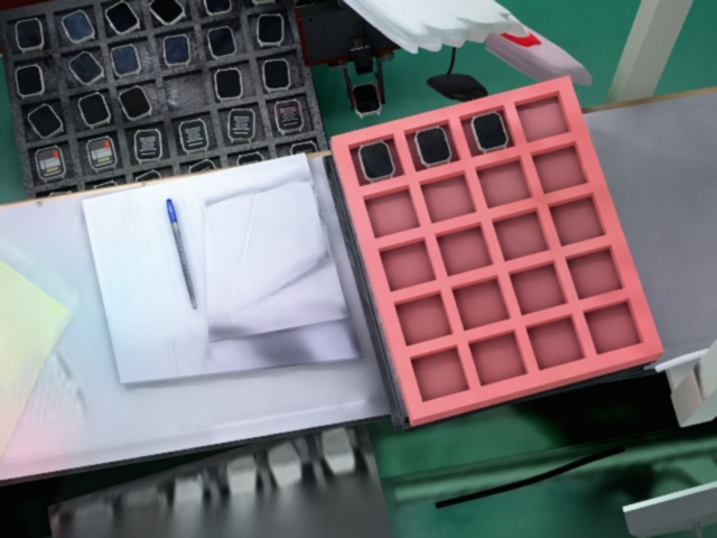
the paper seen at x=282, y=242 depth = 1.91 metres
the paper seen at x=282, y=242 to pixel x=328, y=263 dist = 0.06 metres
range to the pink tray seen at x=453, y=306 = 1.79 metres
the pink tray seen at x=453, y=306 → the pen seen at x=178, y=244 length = 0.37 metres
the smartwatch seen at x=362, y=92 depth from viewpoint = 2.21 metres
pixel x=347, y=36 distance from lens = 2.12 metres
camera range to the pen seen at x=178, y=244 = 1.91 metres
